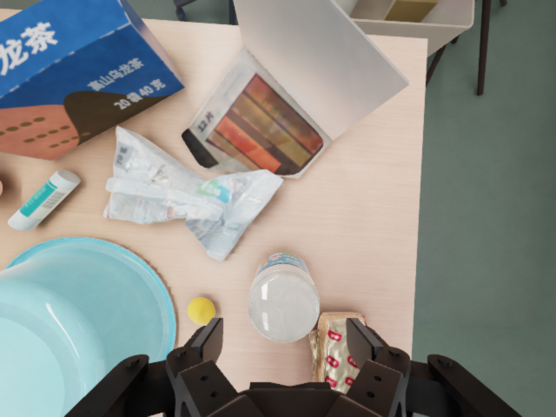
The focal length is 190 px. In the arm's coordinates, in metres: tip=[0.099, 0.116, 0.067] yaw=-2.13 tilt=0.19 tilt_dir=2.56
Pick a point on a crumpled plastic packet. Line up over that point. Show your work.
Crumpled plastic packet: at (223, 210)
Spot straight below the gripper: (283, 301)
Gap right in the picture ≈ -0.066 m
Gap up in the picture ≈ 0.079 m
Picture right, in the arm's axes = (cos(yaw), sin(yaw)) = (cos(-2.13), sin(-2.13)) = (-0.531, -0.848)
Picture up, in the arm's axes = (-sin(yaw), cos(yaw)) = (0.848, -0.531)
Move = gap right · picture right + gap up · picture up = -0.066 · (-0.531, -0.848) + 0.079 · (0.848, -0.531) = (0.102, 0.014) m
Goal = tip + move = (0.099, 0.116) + (0.102, 0.014) = (0.201, 0.130) m
Length of the move = √(0.102² + 0.014²) = 0.103 m
Already lined up (within 0.02 m)? 0.103 ≥ 0.02, so no
